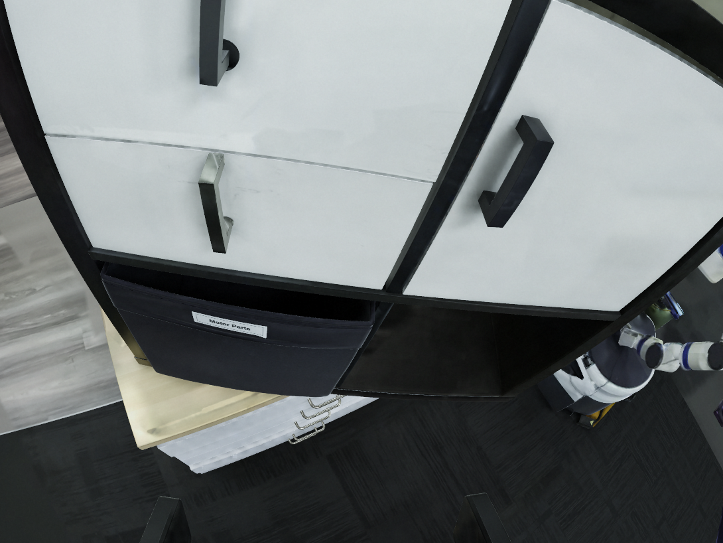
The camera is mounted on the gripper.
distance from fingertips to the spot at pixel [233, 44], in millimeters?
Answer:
237 mm
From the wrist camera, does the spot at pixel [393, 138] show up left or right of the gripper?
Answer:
Right
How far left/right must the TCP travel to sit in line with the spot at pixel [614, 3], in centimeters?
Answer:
17.2 cm to the right
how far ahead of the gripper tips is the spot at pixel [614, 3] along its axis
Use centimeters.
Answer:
8.8 cm
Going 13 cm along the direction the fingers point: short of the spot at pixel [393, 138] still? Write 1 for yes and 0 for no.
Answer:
1
